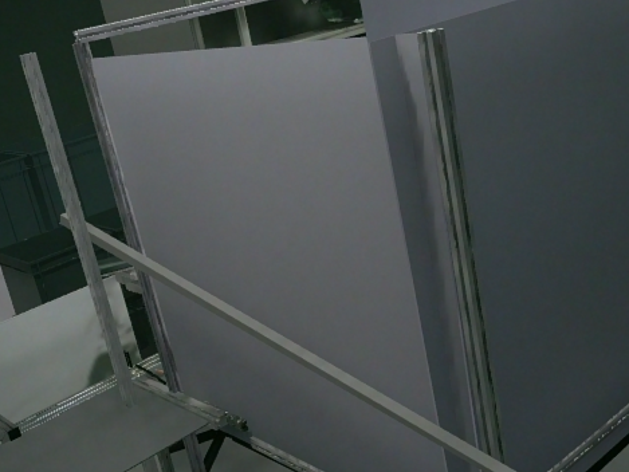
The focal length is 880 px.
**Question:** For the point at (240, 388) and the point at (203, 74), which is farther from the camera?
**Answer:** point at (240, 388)

**Question:** Give me the range from the camera to the point at (263, 409). In metres, please. Leave out the unit.
**Answer:** 2.14

**Question:** Pick the farther one: the point at (252, 154) or the point at (346, 129).
**Answer:** point at (252, 154)

**Question:** Depth of the point at (466, 195) from the viewer (metres)? Leave out the unit.
**Answer:** 1.38

**Question:** If you stretched a string from the point at (263, 409) straight to the point at (240, 388), how long would it be (metres)? Leave out the unit.
**Answer:** 0.09

**Question:** Quick one: depth of the point at (512, 180) (metres)? Leave out the unit.
**Answer:** 1.61

